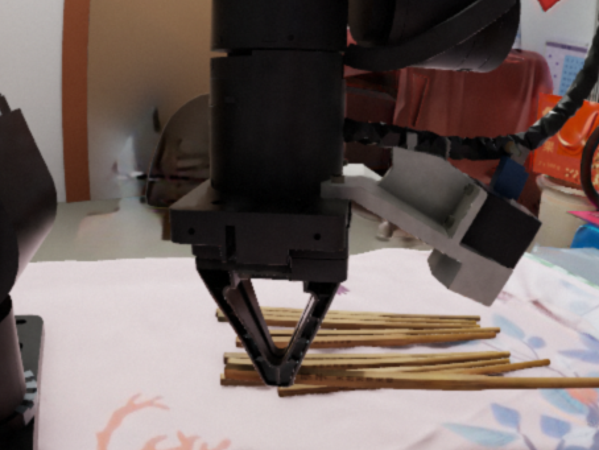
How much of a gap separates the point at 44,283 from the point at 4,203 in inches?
10.32

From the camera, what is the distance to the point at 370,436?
0.280 metres

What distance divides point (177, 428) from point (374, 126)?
0.626 feet

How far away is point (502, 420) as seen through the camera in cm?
30.2

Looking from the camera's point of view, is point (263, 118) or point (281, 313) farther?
point (281, 313)

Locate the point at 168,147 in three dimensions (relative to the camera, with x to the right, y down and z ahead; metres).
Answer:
(-0.547, -0.319, 2.103)

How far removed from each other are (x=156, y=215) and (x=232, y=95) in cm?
197.7

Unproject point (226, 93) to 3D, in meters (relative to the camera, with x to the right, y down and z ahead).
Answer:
(-0.028, -0.050, 0.194)

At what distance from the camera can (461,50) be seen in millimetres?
204

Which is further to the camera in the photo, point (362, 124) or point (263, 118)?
point (362, 124)

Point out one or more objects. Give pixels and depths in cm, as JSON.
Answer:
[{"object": "tan bamboo chopstick", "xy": [342, 378], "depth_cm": 24.6}]

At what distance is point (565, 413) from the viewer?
0.307m

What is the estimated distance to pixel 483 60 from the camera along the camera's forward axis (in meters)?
0.210

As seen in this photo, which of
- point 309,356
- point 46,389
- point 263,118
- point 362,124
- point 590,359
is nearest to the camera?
point 263,118

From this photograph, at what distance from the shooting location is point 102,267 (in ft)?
1.459

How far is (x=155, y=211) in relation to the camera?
2.130 m

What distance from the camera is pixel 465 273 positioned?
209 mm

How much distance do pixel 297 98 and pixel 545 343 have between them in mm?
334
